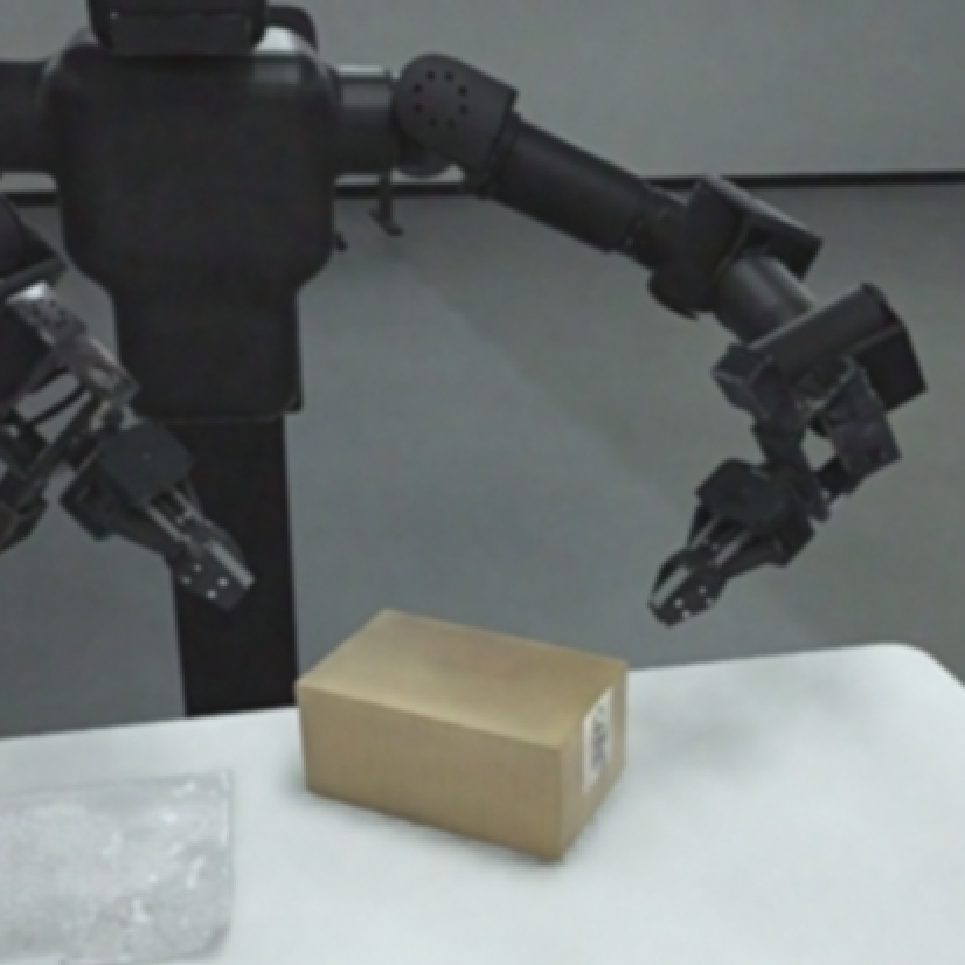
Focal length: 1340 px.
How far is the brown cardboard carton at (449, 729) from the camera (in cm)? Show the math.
Real span ≈ 26.4 cm
Edge pixels: (296, 695), (623, 768)
Apparent span = √((623 - 296)² + (768 - 695)²) = 335 px
Depth = focal length × real span / apparent span = 1340 × 26.4 / 335 = 105.6 cm
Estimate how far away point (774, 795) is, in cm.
108.6
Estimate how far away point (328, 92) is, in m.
1.240
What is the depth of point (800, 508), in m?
1.025
